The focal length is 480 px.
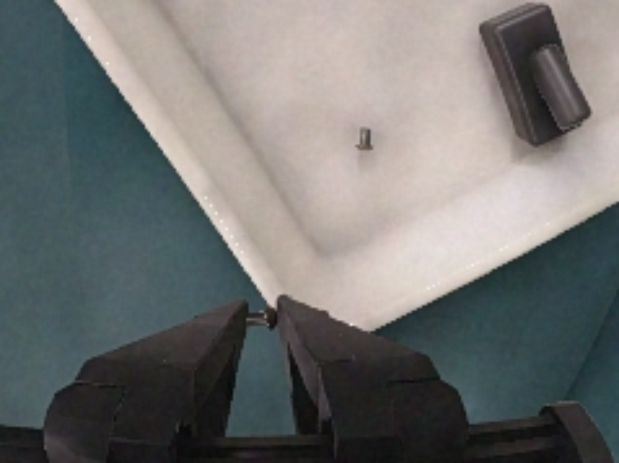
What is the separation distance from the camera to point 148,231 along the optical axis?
0.755 ft

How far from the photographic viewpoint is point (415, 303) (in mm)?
213

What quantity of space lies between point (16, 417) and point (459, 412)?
1.041 feet

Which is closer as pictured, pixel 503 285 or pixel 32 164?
pixel 32 164

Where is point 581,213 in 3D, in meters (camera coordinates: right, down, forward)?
(0.128, -0.012, 0.202)

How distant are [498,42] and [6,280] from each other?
0.912ft

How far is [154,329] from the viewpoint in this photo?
25.5 centimetres

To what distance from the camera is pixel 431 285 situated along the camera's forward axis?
0.21 metres

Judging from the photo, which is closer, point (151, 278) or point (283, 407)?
point (151, 278)

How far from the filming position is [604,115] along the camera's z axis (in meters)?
0.23

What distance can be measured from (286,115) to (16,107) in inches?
5.09

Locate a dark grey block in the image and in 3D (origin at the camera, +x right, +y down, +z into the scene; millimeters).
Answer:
(532, 29), at (99, -91, 184)

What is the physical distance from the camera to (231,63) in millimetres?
201

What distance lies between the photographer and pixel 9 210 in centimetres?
21.5

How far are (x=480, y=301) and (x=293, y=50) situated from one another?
175 mm

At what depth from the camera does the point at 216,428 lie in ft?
0.39

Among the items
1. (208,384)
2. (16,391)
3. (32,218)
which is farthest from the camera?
(16,391)

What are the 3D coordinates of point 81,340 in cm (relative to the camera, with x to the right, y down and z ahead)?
(-13.3, 6.2, 25.2)
